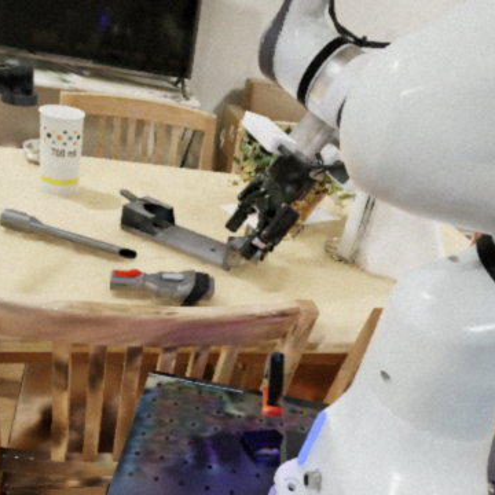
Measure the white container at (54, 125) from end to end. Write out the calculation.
True size ≈ 19.1 cm
Edge pixels: (61, 106), (61, 194)
Size in the image = 194 - 106 = 88 px
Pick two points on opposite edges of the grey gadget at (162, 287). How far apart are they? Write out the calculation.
True size ≈ 16.8 cm
Edge pixels: (110, 287), (214, 287)
Size in the image = 214 - 110 = 104 px
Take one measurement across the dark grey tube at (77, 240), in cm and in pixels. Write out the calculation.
True size ≈ 24.4 cm
Edge pixels: (0, 215), (129, 258)
Size in the image = √((129 - 0)² + (258 - 215)²) = 136 px
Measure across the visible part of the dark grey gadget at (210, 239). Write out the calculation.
True size ≈ 30.2 cm
Edge pixels: (121, 215), (268, 255)
Size in the image = √((268 - 121)² + (255 - 215)²) = 152 px
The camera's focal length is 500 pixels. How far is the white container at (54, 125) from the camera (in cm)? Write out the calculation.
Depth = focal length · true size / size in the image = 500 · 19.1 / 88 = 108.5 cm
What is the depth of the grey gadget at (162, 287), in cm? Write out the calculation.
Depth = focal length · true size / size in the image = 500 · 16.8 / 104 = 80.8 cm
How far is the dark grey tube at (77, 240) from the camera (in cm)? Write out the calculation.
Depth = focal length · true size / size in the image = 500 · 24.4 / 136 = 89.7 cm
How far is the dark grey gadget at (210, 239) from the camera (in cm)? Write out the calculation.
Depth = focal length · true size / size in the image = 500 · 30.2 / 152 = 99.3 cm
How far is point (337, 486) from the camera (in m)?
0.385
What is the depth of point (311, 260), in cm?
107.4
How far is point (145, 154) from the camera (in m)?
1.605
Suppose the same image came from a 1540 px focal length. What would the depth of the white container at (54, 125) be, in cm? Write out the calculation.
Depth = focal length · true size / size in the image = 1540 · 19.1 / 88 = 334.3 cm
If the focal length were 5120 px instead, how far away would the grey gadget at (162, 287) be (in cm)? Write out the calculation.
Depth = focal length · true size / size in the image = 5120 · 16.8 / 104 = 827.1 cm
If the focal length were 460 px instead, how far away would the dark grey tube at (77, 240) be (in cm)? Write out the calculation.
Depth = focal length · true size / size in the image = 460 · 24.4 / 136 = 82.5 cm
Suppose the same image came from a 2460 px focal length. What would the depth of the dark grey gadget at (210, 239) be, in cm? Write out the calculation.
Depth = focal length · true size / size in the image = 2460 · 30.2 / 152 = 488.8 cm
